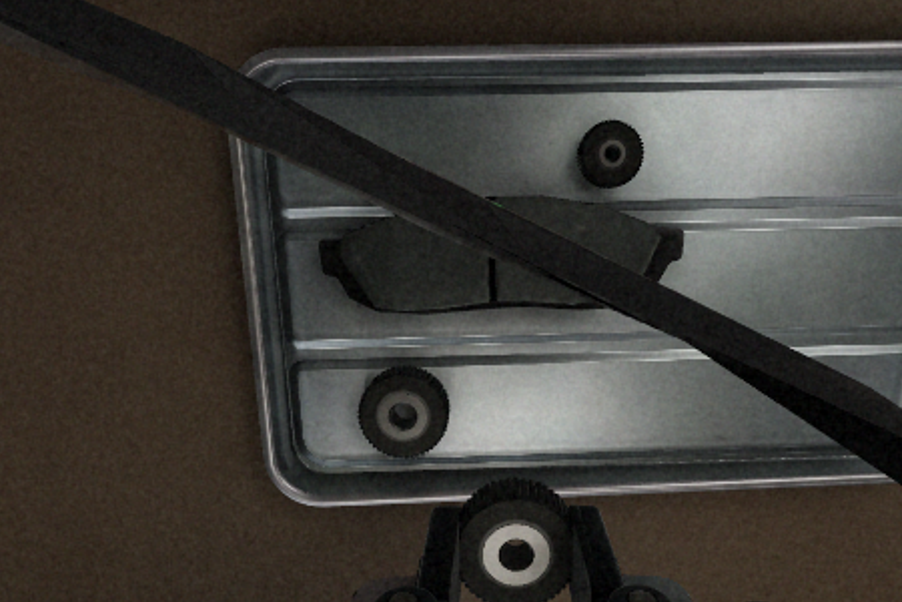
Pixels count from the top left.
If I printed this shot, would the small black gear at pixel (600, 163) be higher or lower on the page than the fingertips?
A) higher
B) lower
A
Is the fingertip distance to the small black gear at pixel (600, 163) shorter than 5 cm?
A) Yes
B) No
B
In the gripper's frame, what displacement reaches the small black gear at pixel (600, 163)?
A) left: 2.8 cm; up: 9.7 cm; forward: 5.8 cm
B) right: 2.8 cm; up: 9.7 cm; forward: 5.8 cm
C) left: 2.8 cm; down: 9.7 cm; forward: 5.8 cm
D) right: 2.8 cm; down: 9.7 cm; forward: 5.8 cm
B
